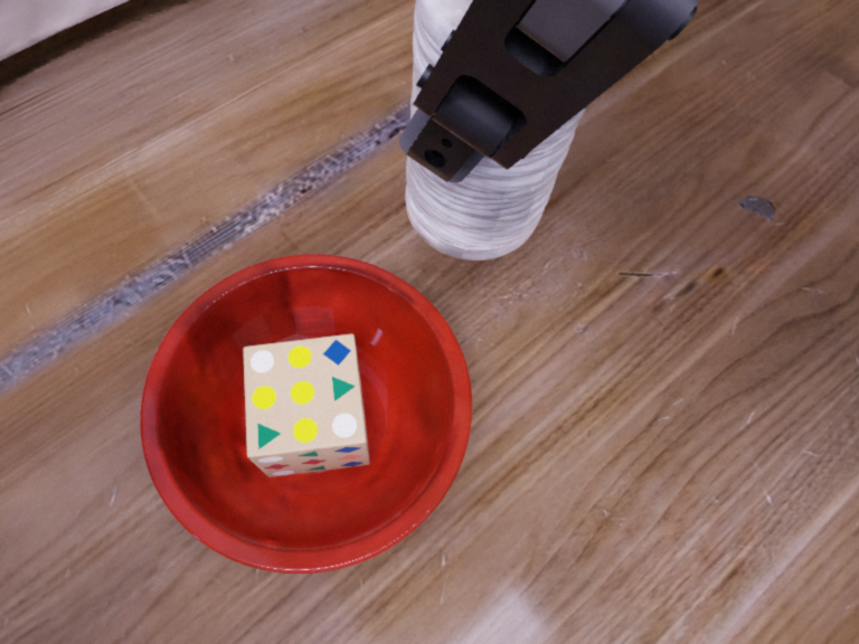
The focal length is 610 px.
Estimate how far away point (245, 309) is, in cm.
34.5
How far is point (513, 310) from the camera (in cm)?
38.8
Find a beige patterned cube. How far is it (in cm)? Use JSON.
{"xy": [305, 404], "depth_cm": 29.5}
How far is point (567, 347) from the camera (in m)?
0.378
